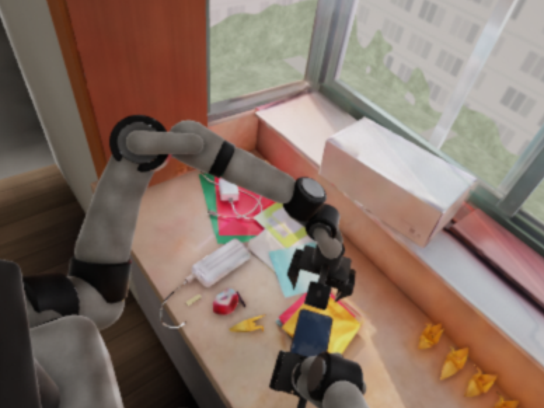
* **true distance the red paper sheet @ (234, 225) to the white power bank @ (208, 274):** 0.200 m
* **camera range to pixel (209, 264):** 1.017 m
* **camera-to-finished crane @ (457, 362) distance:** 0.898 m
* **nearer item, pixel (117, 268) vs the white power bank @ (208, 274):** pixel (117, 268)
* **the white box @ (424, 180) depth (from camera):** 0.907 m
* **pixel (166, 253) depth value:** 1.065 m
* **the red paper sheet @ (234, 225)/pixel (276, 365) farther from lens:** the red paper sheet @ (234, 225)
